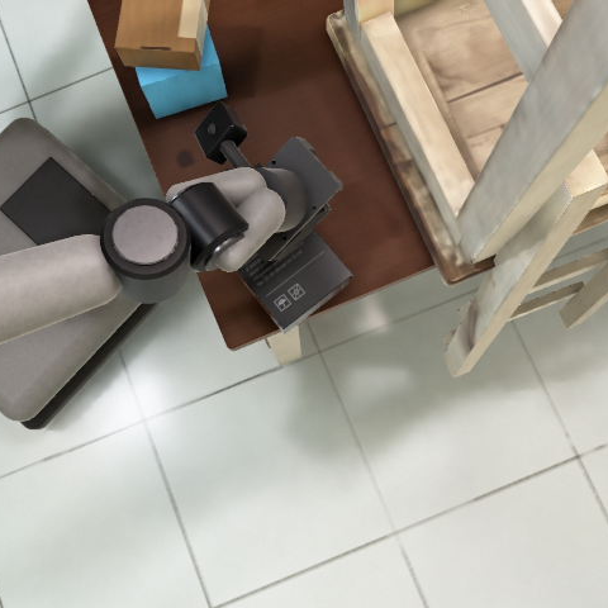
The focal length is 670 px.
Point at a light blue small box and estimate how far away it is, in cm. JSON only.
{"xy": [166, 91], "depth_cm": 72.0}
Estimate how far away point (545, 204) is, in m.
0.533
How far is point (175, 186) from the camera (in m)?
0.541
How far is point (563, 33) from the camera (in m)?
0.307
